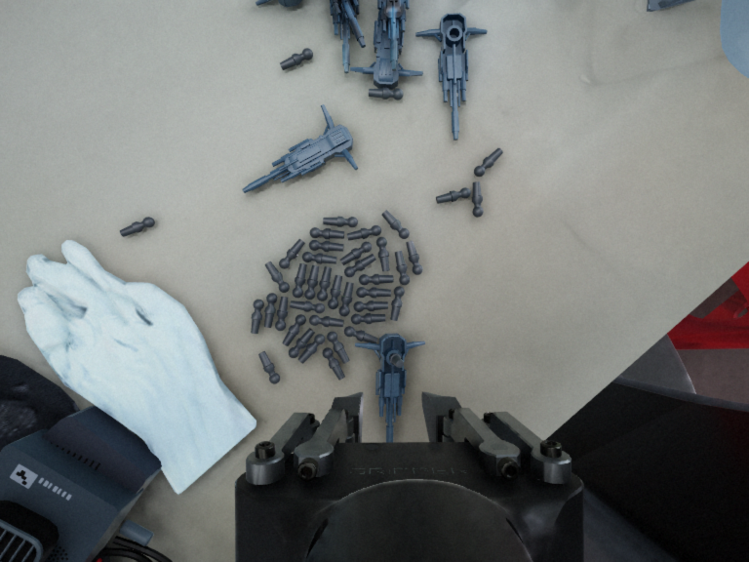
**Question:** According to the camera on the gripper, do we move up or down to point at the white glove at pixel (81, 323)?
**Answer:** Up

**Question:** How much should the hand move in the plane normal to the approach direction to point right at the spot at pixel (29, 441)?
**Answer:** 21.5 cm to the left, then 3.2 cm down

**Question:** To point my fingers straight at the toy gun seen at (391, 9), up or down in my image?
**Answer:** Up

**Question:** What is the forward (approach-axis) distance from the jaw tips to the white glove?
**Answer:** About 4.3 cm

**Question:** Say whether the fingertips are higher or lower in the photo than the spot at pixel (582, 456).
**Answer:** Higher

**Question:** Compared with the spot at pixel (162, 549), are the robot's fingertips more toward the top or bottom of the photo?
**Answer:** Top

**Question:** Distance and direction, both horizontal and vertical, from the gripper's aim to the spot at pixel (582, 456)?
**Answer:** 20.5 cm to the right, then 11.9 cm down

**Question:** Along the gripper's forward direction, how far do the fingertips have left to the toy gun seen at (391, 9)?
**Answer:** About 3.0 cm

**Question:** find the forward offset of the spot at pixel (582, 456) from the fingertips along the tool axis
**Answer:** About 20.1 cm

